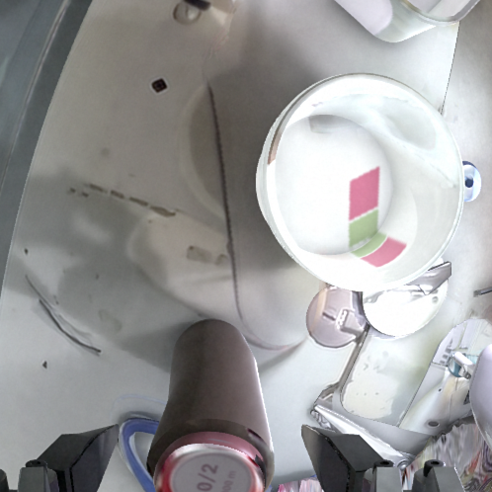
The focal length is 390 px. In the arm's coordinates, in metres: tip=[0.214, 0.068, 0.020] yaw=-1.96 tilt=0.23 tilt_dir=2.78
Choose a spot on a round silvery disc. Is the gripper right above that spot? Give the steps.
Round silvery disc: pixel (386, 313)
Spot straight below the gripper: (209, 346)
Offset right in the image ≈ 0.113 m
Offset up in the image ≈ 0.023 m
Image right, in the arm's axes = (cos(yaw), sin(yaw)) = (cos(-1.96), sin(-1.96)) = (-0.379, -0.925)
Image up, in the arm's axes = (-sin(yaw), cos(yaw)) = (0.925, -0.379)
Move = offset right × image right + offset up × image up = 0.113 × (-0.379, -0.925) + 0.023 × (0.925, -0.379) = (-0.022, -0.113) m
Goal = tip + move = (0.214, 0.068) + (-0.022, -0.113) = (0.192, -0.045) m
Distance to move = √((-0.022)² + (-0.113)²) = 0.115 m
Lined up (within 0.02 m)? 0.115 ≥ 0.02, so no
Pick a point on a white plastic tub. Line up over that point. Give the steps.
White plastic tub: pixel (344, 156)
Spot straight below the gripper: (209, 346)
Offset right in the image ≈ 0.079 m
Offset up in the image ≈ 0.119 m
Image right, in the arm's axes = (cos(yaw), sin(yaw)) = (cos(-1.96), sin(-1.96)) = (-0.379, -0.925)
Image up, in the arm's axes = (-sin(yaw), cos(yaw)) = (0.925, -0.379)
Move = offset right × image right + offset up × image up = 0.079 × (-0.379, -0.925) + 0.119 × (0.925, -0.379) = (0.080, -0.118) m
Goal = tip + move = (0.214, 0.068) + (0.080, -0.118) = (0.294, -0.050) m
Distance to move = √(0.080² + (-0.118)²) = 0.143 m
Lined up to begin with (within 0.02 m)? 0.143 ≥ 0.02, so no
